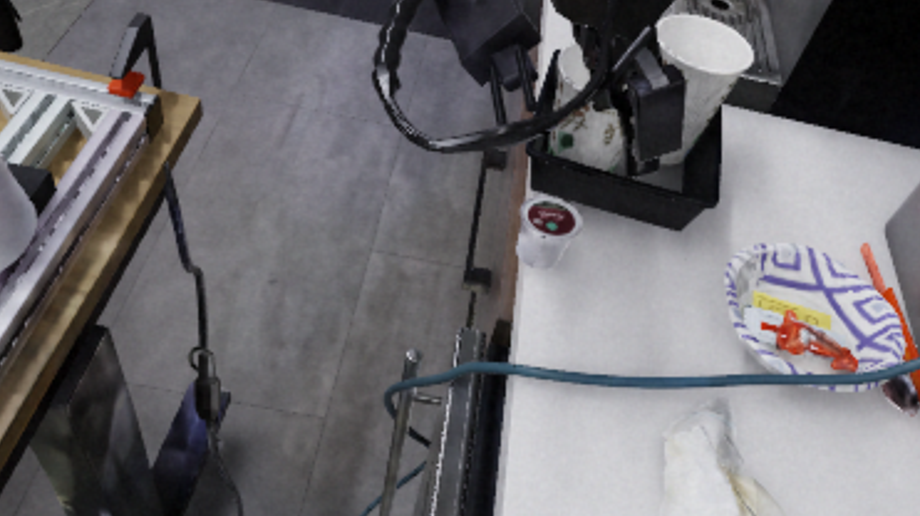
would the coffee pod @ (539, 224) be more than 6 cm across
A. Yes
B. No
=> B
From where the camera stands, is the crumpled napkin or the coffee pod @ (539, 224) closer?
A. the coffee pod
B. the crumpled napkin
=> B
